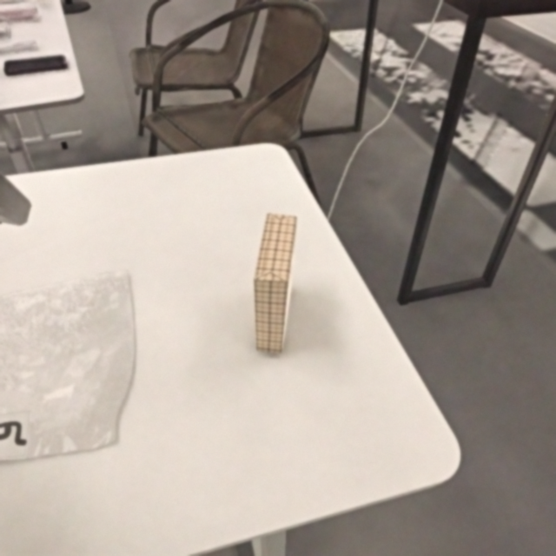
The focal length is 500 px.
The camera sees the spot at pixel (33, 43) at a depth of 1.4 m.
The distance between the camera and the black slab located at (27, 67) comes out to 1.3 m.
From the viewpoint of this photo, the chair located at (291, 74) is 1.7 m away.
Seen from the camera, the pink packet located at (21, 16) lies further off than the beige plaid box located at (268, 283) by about 1.2 m.
